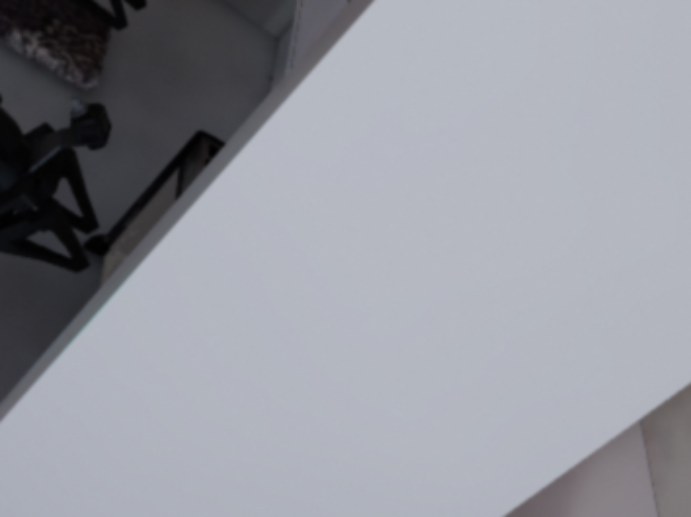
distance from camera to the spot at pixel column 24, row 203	976 mm
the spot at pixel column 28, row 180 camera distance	983 mm
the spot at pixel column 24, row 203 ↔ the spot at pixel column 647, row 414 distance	520 mm
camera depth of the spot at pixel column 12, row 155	991 mm
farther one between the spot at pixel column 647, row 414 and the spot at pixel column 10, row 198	The spot at pixel column 10, row 198
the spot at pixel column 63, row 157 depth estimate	1040 mm
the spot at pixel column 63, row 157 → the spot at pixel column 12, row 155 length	58 mm
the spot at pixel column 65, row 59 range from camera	1473 mm
